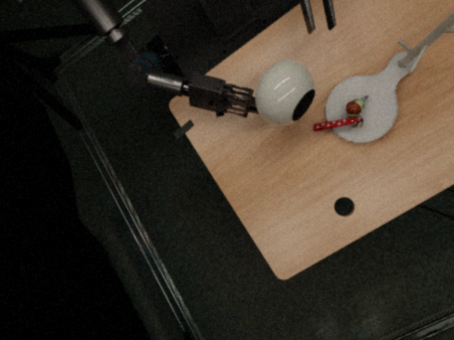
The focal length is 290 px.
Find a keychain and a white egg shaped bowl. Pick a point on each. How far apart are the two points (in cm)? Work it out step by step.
Keychain: at (352, 110), depth ≈ 69.3 cm
White egg shaped bowl: at (284, 87), depth ≈ 57.8 cm
Offset across the image ≈ 19.2 cm
Depth offset = 69.3 - 57.8 = 11.5 cm
Total distance = sqrt(offset across the image^2 + depth offset^2) = sqrt(19.2^2 + 11.5^2) = 22.4 cm
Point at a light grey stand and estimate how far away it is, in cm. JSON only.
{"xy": [379, 97], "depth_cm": 71.1}
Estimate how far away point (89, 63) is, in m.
1.64
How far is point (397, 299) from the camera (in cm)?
128.5
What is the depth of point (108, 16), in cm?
64.7
